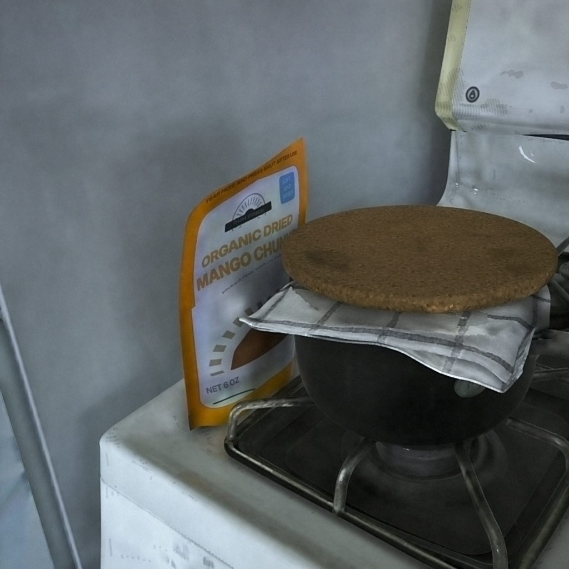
- the stove grate at (358,521) vs the white checkered cloth at (481,349) depth delta (inches): 3.0
- measured depth of the round cork coaster at (448,270) (inches): 16.0
- depth reading for pixel (275,178) (inches): 18.3
- line length the stove grate at (358,521) to pixel (440,240) (inches): 7.5
- pixel (58,343) depth estimate (inches): 19.1
- distance from camera to pixel (440,240) (inches): 17.9
